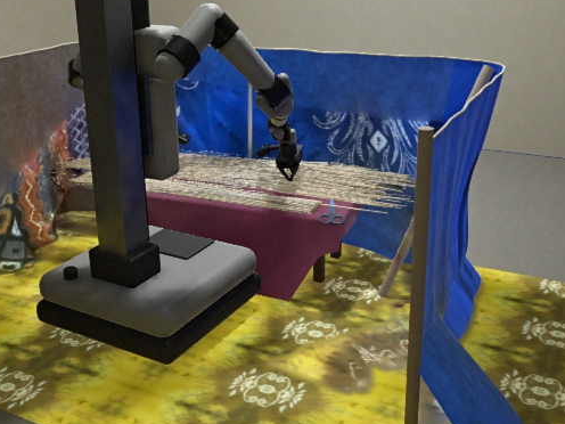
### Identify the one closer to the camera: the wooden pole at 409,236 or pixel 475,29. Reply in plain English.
Looks like the wooden pole at 409,236.

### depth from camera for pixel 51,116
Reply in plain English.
2.82 m or so.

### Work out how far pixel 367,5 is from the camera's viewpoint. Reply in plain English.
Depth: 3.82 m.

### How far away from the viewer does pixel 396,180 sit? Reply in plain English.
The depth is 2.48 m.

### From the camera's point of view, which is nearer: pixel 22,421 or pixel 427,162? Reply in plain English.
Pixel 427,162 is closest.

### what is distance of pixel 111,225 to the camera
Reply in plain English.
About 2.01 m.

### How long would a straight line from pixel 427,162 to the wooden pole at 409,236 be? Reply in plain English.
I'd say 0.89 m.

